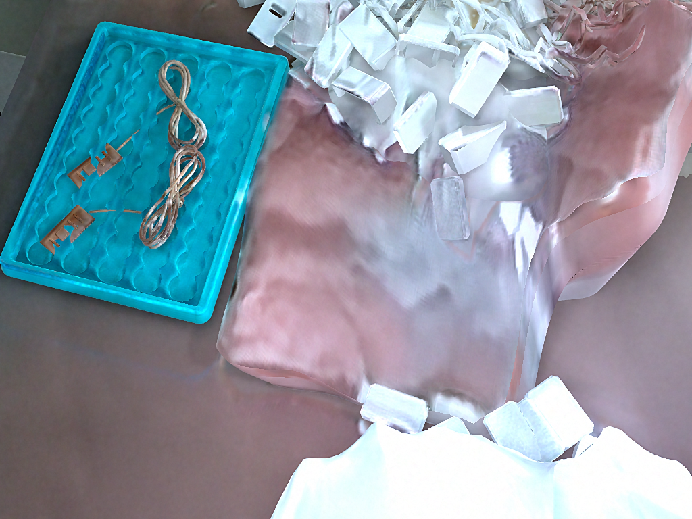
Question: Can you tell if the surface at 319,488 is closer to the camera than the surface at 524,211? Answer yes or no.
Answer: yes

Question: Is the surface at 689,32 less than 40 in out from the lens? Answer yes or no.
Answer: yes

Question: I want to know how far the surface at 530,35 is from the camera.
Answer: 19.8 in

Question: How far are the surface at 444,16 and the surface at 319,488 from each other?
Answer: 8.4 in

